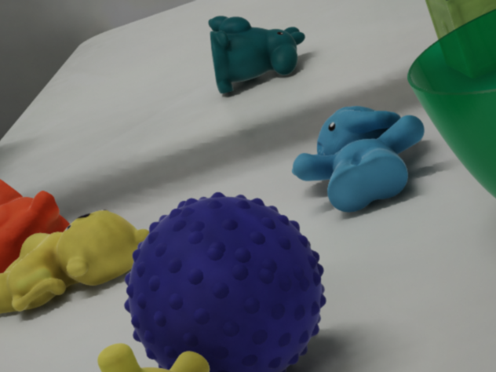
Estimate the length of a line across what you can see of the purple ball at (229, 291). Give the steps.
True size: about 8.4 cm
Opposite edges: (133, 251), (319, 329)
Size in the image = sqrt((319 - 133)^2 + (329 - 251)^2) = 202 px
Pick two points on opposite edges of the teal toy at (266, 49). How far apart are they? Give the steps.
True size: about 6.6 cm
Opposite edges: (212, 55), (296, 46)
Size in the image = sqrt((296 - 212)^2 + (55 - 46)^2) = 84 px
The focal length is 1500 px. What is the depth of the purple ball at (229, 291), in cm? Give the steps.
Depth = focal length * true size / size in the image = 1500 * 8.4 / 202 = 62.4 cm
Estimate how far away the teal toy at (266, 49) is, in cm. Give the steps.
Depth = focal length * true size / size in the image = 1500 * 6.6 / 84 = 117.9 cm
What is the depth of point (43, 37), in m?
1.603
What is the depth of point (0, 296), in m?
0.847
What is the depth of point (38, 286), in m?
0.830
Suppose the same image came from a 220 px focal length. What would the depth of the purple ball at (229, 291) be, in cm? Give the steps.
Depth = focal length * true size / size in the image = 220 * 8.4 / 202 = 9.1 cm
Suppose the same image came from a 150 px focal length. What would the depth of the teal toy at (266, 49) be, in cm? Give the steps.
Depth = focal length * true size / size in the image = 150 * 6.6 / 84 = 11.8 cm
